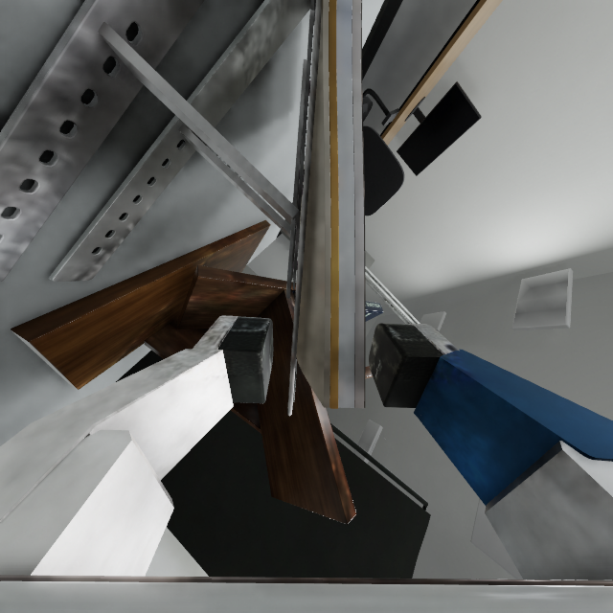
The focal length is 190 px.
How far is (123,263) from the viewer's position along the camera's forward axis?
0.15 meters

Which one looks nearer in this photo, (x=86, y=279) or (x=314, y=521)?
(x=86, y=279)

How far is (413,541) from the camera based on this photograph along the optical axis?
666mm

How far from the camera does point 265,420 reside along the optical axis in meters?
0.28

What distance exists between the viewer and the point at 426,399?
0.04 meters

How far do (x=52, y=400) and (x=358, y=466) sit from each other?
0.77 metres

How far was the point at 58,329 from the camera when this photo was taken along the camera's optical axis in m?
0.13

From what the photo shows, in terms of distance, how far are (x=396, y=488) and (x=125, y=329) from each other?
3.091 ft

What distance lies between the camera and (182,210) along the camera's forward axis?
156 mm

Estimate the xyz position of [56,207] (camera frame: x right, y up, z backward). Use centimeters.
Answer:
(-11.9, 4.7, -8.9)

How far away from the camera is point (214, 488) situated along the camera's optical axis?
48.5 cm

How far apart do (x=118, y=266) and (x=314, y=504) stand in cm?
28.8

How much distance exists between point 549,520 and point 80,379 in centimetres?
33.1

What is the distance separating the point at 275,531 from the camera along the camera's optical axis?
51.7cm

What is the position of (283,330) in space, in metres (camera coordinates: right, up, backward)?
(-0.032, -0.034, -0.260)

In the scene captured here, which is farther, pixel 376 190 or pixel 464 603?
pixel 376 190

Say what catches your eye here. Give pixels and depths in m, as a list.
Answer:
- laptop stand (87, 50): 0.063 m

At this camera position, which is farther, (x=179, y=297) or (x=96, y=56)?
(x=179, y=297)
